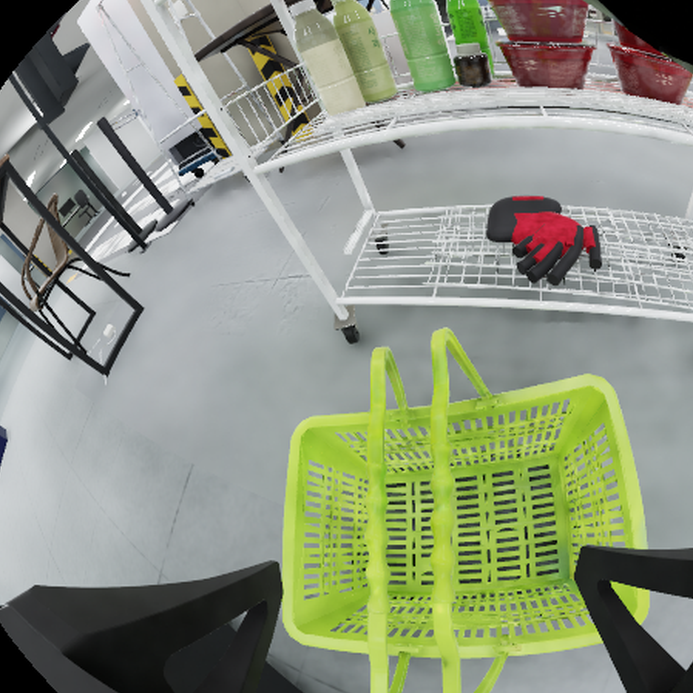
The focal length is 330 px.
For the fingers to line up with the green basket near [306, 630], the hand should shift 99 millimeters to the left.
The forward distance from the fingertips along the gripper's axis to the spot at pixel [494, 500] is 330 millimeters.
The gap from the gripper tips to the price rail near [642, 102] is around 445 millimeters.
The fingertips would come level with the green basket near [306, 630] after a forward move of 159 millimeters.
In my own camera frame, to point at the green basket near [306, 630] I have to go down.
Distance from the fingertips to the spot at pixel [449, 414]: 232 millimeters.
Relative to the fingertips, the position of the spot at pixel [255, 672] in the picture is lower.
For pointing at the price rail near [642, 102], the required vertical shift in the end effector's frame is up.
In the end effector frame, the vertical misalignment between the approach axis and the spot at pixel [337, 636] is 192 millimeters down.
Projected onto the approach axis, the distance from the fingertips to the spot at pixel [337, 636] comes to 149 millimeters.
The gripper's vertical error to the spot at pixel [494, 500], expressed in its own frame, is 121 millimeters down.
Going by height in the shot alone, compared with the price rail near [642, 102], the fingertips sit lower.
